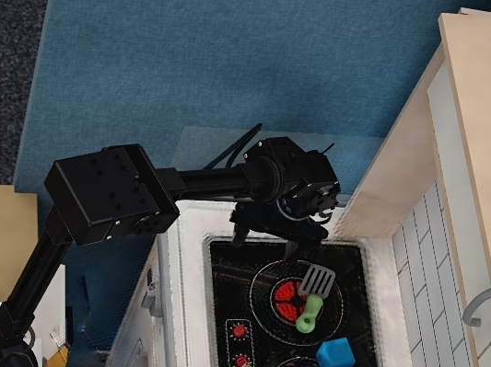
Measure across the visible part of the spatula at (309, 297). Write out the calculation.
Physical size ~ 3.0 cm
Opposite edges: (297, 292), (322, 303)
Size in pixels = sqrt((322 - 297)**2 + (303 - 292)**2) = 27 px
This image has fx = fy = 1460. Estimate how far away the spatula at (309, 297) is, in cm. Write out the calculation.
Distance = focal length * physical size / size in pixels = 1460 * 3.0 / 27 = 162.2 cm
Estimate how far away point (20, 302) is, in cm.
132.4
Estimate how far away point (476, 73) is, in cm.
131.3
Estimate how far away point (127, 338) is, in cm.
189.5
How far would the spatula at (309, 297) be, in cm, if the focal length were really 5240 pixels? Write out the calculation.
Distance = focal length * physical size / size in pixels = 5240 * 3.0 / 27 = 582.2 cm
